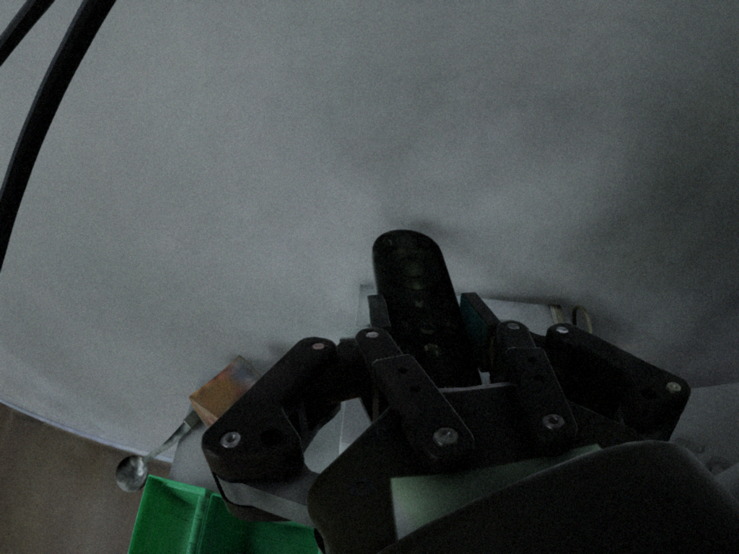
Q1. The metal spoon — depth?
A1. Roughly 233 mm

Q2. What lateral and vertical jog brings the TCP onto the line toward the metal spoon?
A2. 225 mm to the left, 156 mm down

